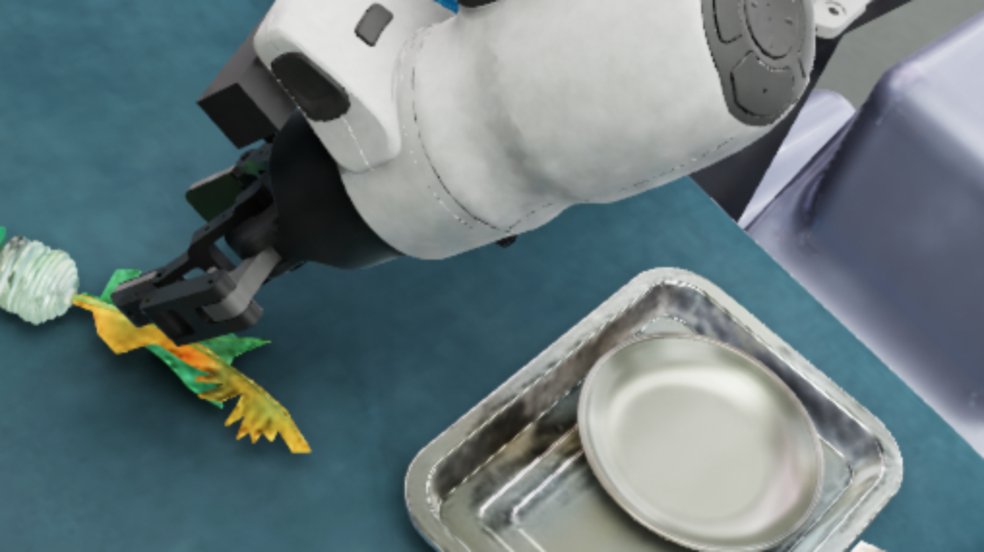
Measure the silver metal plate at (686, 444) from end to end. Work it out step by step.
True size ≈ 13.6 cm
Endpoints: (608, 350), (794, 536)
Size in pixels = √((794 - 608)² + (536 - 350)²) = 263 px
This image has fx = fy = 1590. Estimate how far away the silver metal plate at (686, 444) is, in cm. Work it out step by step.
Distance = focal length · true size / size in pixels = 1590 · 13.6 / 263 = 82.2 cm
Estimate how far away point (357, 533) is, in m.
0.769
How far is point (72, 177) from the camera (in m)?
0.873
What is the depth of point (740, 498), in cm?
83.3
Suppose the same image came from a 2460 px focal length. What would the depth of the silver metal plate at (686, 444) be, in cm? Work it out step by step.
Distance = focal length · true size / size in pixels = 2460 · 13.6 / 263 = 127.2 cm
